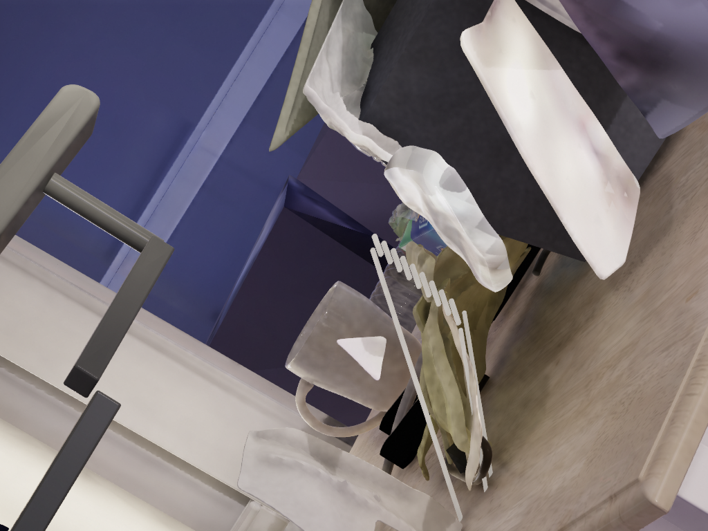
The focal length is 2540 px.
> distance camera point (426, 327)
In m, please. Return JSON.
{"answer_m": 1.79}
> Check which of point (231, 458) and point (693, 15) is farther from the camera. Return JSON.
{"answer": "point (231, 458)"}
> Which one is closer to the lens, point (313, 367) or point (155, 254), in this image? Return JSON.
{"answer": "point (155, 254)"}
> So how far is point (231, 458) from point (155, 254) (m)? Return JSON.
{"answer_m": 1.09}
